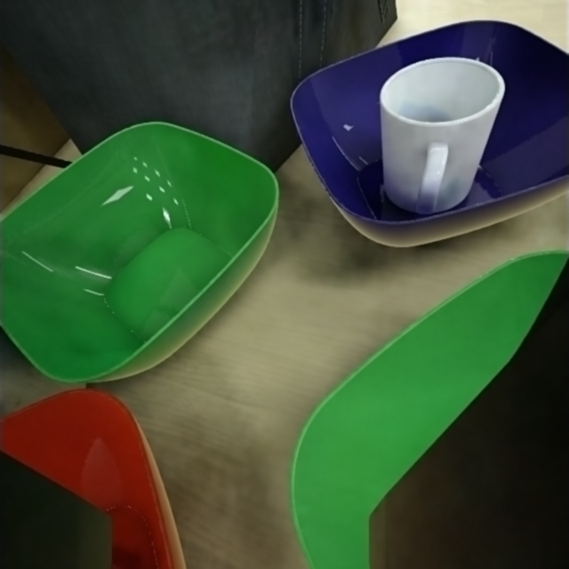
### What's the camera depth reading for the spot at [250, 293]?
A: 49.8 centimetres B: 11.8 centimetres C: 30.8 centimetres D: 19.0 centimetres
C

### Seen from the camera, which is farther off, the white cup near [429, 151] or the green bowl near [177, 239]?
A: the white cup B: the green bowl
B

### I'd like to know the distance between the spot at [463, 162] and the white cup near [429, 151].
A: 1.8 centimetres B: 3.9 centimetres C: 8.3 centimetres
B

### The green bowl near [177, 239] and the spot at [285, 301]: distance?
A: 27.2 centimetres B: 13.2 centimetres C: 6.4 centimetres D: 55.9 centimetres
B

